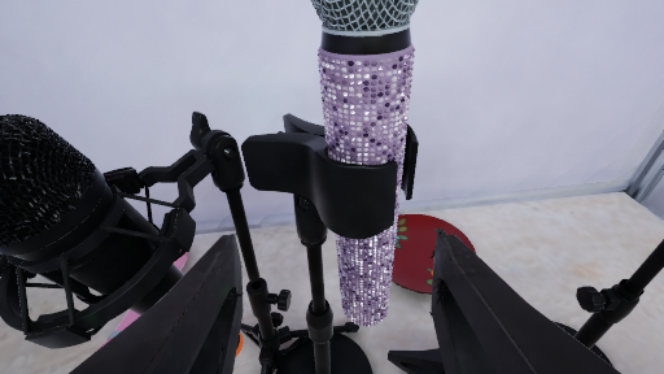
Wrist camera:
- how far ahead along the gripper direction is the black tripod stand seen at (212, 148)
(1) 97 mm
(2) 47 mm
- 1
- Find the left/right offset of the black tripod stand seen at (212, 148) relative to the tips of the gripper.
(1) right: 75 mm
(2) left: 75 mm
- 2
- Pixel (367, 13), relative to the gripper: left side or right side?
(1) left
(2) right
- 2
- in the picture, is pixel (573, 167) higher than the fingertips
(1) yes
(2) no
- 1
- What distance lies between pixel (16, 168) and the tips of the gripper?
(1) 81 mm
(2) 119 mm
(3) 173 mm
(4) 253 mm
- 2
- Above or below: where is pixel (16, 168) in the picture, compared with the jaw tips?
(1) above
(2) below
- 1
